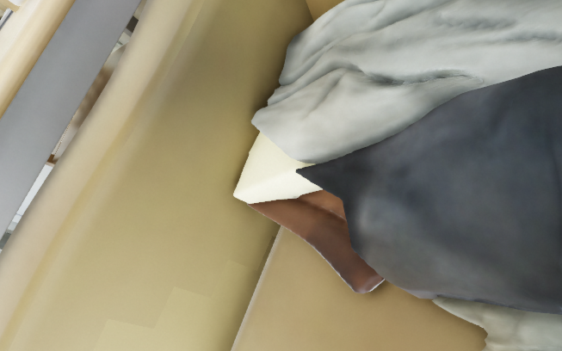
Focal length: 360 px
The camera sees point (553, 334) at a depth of 9 inches.
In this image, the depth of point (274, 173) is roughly 15 inches.
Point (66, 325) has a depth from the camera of 13 inches.
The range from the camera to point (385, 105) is 12 inches.
